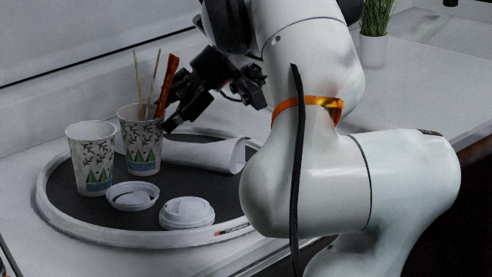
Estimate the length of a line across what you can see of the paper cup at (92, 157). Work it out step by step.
Physical size: about 7.3 cm
Opposite edges: (72, 162), (113, 153)
Apparent size = sqrt((113 - 72)^2 + (162 - 153)^2) = 42 px
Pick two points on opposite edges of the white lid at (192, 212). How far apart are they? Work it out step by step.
Physical size: about 8.9 cm
Opposite edges: (159, 212), (214, 212)
Apparent size = 214 - 159 = 55 px
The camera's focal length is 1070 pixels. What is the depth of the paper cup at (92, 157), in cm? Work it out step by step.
Depth = focal length * physical size / apparent size = 1070 * 7.3 / 42 = 186.0 cm
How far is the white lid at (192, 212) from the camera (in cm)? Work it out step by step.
Depth = focal length * physical size / apparent size = 1070 * 8.9 / 55 = 173.1 cm
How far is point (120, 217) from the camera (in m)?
1.776
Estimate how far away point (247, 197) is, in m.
1.166
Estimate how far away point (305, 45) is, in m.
1.236
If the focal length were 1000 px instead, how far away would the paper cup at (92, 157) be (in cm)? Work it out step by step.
Depth = focal length * physical size / apparent size = 1000 * 7.3 / 42 = 173.8 cm
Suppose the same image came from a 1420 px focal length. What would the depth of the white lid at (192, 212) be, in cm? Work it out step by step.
Depth = focal length * physical size / apparent size = 1420 * 8.9 / 55 = 229.8 cm
